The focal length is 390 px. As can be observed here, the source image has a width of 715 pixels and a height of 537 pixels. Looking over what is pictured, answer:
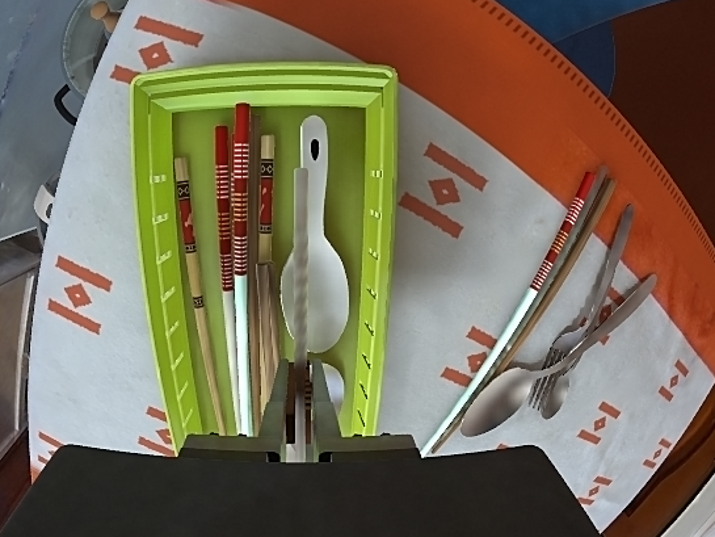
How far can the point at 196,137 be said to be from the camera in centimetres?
18.3

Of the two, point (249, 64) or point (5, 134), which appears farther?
point (5, 134)

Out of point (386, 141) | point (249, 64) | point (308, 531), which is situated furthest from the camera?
point (386, 141)

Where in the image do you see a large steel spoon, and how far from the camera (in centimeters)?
(510, 381), 25.9 centimeters

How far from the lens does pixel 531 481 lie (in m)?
0.075

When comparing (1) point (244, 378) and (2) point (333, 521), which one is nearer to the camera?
(2) point (333, 521)

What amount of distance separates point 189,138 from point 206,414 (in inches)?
6.78

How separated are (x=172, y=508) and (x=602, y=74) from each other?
3.298 feet

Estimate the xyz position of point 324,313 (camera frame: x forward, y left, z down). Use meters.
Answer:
(0.217, 0.019, 0.025)

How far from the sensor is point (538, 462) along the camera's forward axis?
8.1 centimetres

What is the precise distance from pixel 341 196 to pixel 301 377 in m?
0.099

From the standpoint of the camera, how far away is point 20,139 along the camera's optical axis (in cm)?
48.4

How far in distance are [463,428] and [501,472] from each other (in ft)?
0.595

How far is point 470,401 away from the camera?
0.835 feet

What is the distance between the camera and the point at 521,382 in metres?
0.259

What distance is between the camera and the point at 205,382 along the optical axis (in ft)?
0.723

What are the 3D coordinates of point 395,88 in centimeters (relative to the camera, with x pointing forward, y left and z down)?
(15.3, -1.8, -7.6)

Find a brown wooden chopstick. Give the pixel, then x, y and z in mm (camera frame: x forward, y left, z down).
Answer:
(253, 217), at (193, 53, -27)

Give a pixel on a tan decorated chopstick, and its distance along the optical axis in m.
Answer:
(197, 301), 0.200 m

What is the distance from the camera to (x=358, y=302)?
0.729 feet
